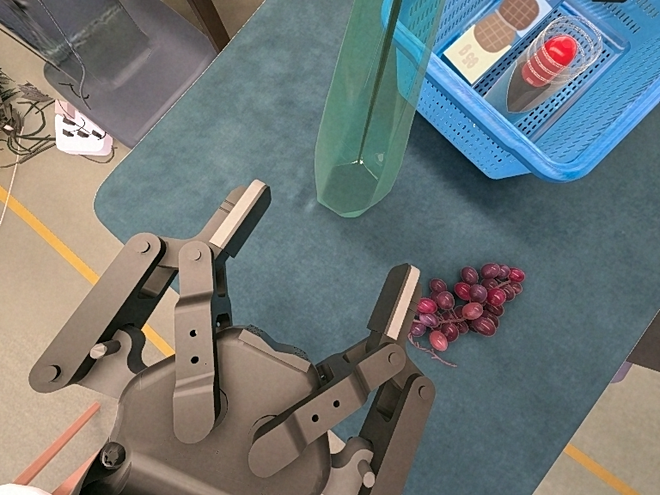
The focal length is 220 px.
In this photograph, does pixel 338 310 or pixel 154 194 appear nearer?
pixel 338 310

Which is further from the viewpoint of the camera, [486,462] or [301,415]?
[486,462]

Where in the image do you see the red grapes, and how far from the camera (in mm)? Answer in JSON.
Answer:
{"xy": [427, 314], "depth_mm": 263}

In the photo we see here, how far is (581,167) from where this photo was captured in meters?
0.198

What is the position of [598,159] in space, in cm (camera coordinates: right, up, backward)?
(24.4, 8.0, -19.9)

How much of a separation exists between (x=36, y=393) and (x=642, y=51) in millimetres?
2146

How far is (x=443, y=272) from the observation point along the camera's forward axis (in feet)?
0.970

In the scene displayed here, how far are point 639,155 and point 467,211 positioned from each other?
0.251 meters

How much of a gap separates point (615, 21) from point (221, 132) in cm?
57.2

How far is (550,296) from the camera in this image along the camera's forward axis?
0.950 feet

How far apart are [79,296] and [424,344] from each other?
61.45 inches

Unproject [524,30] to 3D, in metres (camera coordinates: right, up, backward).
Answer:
(0.237, 0.265, -0.267)

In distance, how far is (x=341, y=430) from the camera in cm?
28.1

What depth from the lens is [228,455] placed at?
0.077 m

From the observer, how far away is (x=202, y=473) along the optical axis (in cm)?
7.5

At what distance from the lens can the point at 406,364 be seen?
0.101 metres

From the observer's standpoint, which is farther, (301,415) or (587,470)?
(587,470)

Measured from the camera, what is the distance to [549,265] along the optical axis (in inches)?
11.54
